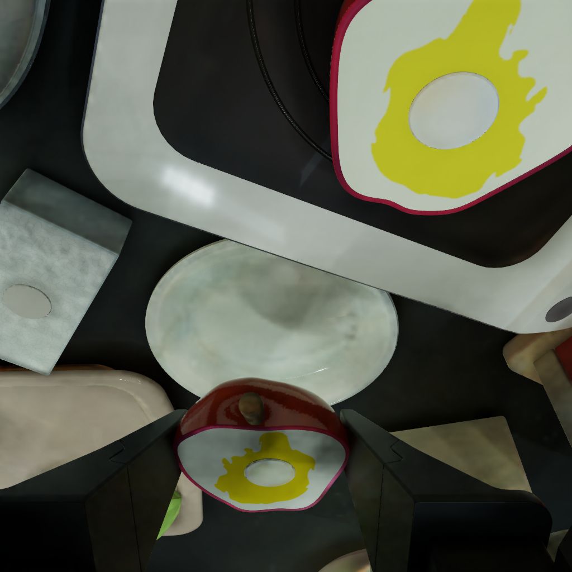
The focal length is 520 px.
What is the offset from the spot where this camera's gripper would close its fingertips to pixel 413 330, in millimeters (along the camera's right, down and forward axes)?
(59, -27, 39)

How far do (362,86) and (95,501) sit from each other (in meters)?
0.099

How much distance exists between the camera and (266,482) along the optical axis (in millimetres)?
171

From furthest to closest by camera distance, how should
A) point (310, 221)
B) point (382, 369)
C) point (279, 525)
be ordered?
point (279, 525), point (382, 369), point (310, 221)

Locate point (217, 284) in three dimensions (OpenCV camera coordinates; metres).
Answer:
(-0.026, -0.001, 0.200)

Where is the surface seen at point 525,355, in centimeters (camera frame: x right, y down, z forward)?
(9.8, 2.9, 21.4)

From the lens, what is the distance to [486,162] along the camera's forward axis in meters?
0.107

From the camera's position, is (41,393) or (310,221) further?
(41,393)

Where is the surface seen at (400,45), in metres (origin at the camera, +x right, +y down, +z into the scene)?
(0.019, -0.041, 0.089)

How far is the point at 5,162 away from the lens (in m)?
0.170

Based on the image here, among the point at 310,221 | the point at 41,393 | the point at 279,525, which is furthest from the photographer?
the point at 279,525

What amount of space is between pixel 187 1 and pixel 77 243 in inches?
3.33

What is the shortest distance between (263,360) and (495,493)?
0.432 feet

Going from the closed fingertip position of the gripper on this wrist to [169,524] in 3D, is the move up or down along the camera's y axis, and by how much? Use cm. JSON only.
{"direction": "down", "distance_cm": 8.5}

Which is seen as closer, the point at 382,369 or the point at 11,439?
the point at 382,369

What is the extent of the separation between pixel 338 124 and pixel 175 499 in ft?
0.784

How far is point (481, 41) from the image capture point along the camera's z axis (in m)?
0.088

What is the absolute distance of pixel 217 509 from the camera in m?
0.321

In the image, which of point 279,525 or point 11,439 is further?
point 279,525

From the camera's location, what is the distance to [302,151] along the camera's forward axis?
13.1 cm

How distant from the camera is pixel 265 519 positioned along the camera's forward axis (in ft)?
1.083

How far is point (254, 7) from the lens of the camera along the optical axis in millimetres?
110

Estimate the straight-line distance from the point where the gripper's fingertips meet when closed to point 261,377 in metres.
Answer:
0.055

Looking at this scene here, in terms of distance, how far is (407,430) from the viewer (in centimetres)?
25.6

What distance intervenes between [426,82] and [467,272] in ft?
0.250

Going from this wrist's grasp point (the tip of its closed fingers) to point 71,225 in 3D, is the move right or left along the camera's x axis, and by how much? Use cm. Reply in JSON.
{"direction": "left", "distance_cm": 6.2}

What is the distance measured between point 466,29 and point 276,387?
11.2 centimetres
